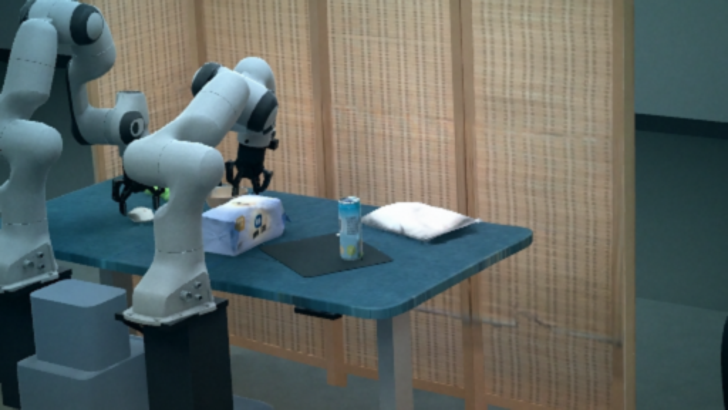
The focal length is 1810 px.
The distance between the lens and the white computer mouse at x=135, y=215 is 4.88 m.
From where the picture was taken, the blue drink can at x=350, y=215 is about 4.44 m away.
The distance between the lens and pixel x=87, y=77 is 4.62 m.
From where the picture was taken, pixel x=54, y=154 is about 4.32 m away.
